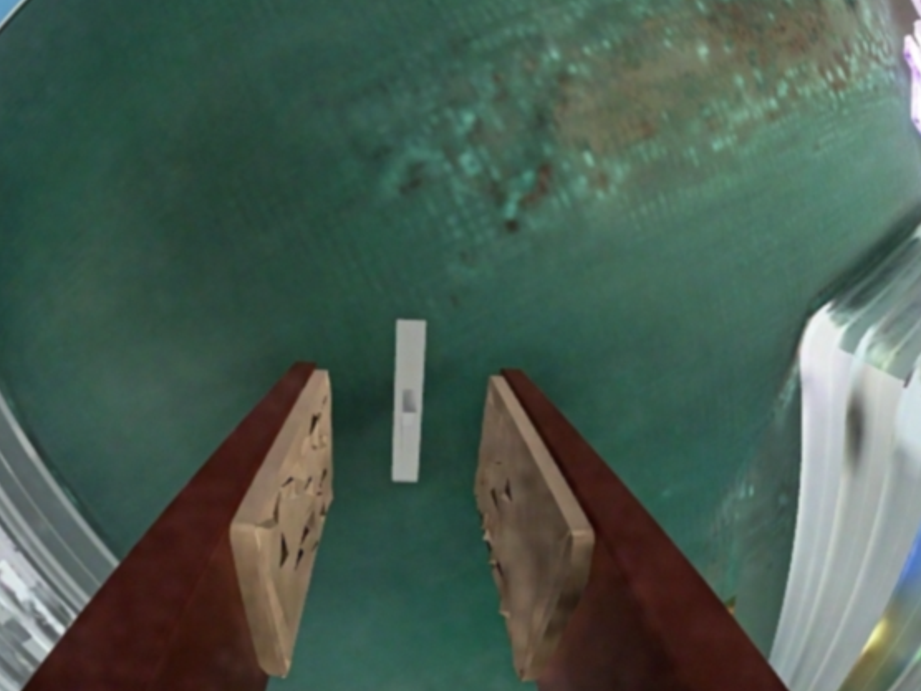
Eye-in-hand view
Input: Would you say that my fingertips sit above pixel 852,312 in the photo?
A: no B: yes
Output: A: no
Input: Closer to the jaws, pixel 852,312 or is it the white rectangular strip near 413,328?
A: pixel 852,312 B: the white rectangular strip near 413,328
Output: B: the white rectangular strip near 413,328
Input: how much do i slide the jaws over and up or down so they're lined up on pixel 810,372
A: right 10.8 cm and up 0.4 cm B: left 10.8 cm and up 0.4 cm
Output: A: right 10.8 cm and up 0.4 cm
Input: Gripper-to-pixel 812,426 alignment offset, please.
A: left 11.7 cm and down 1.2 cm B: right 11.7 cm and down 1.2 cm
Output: B: right 11.7 cm and down 1.2 cm
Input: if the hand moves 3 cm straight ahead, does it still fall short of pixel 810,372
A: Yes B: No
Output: B: No
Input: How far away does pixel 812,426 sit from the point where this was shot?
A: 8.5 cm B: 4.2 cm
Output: A: 8.5 cm
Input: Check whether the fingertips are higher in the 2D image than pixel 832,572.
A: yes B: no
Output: A: yes
